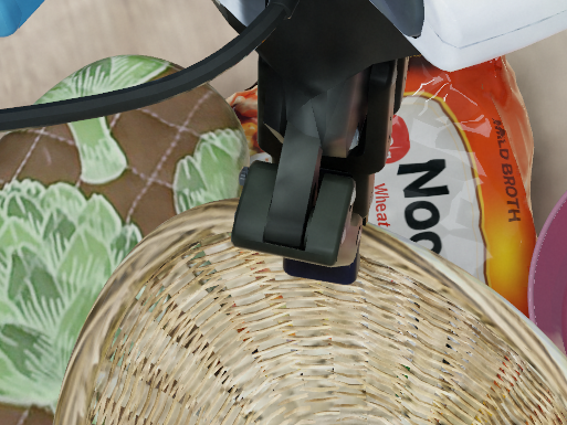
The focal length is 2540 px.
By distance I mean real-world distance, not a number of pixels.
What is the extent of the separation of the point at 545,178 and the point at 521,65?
1.76 inches

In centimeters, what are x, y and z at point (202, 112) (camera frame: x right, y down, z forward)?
(-2.8, -3.5, 88.7)

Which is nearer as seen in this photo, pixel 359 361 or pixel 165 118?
pixel 359 361

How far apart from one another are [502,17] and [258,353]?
0.839 feet

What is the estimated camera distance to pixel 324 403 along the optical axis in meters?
0.776

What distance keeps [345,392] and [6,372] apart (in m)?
0.141

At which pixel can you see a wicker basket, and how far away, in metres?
(294, 415), 0.776 metres

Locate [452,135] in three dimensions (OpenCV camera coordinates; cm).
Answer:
(6.1, -2.8, 91.0)

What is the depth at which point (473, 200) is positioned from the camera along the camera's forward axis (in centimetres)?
90.3

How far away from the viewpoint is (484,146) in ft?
2.979

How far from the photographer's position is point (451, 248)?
0.900m

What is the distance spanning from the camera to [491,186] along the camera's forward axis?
0.903 metres

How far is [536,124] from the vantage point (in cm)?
94.9

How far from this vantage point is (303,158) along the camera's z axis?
63.0 centimetres

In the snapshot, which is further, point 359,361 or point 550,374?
point 359,361

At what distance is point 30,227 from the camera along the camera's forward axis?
87.1 cm

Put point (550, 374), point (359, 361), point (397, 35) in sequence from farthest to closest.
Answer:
point (359, 361) → point (550, 374) → point (397, 35)

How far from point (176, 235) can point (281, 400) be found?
80 millimetres
